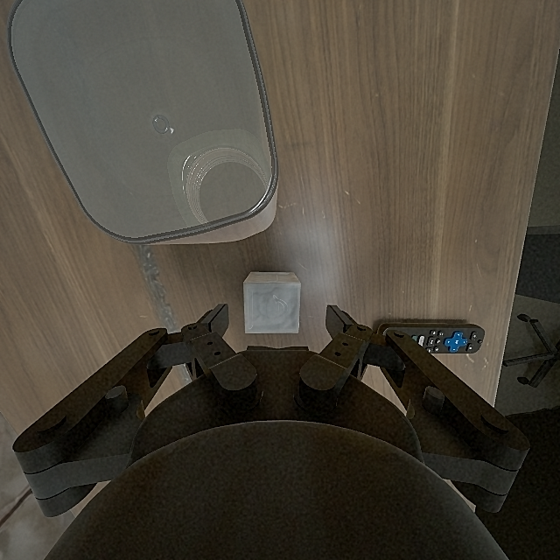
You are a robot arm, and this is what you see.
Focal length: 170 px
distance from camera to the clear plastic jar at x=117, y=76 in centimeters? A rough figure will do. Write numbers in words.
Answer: six centimetres
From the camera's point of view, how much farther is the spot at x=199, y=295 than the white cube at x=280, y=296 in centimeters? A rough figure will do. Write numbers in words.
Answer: five centimetres
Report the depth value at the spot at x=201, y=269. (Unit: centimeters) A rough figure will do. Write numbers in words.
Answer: twenty centimetres
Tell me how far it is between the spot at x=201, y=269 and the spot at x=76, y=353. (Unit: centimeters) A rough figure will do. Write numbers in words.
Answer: twenty-one centimetres
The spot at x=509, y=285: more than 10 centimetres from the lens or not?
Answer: yes
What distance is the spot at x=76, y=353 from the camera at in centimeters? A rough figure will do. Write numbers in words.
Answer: twenty-two centimetres
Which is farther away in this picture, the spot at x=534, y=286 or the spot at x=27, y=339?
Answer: the spot at x=534, y=286
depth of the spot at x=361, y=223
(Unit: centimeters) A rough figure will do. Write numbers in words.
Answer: twenty centimetres
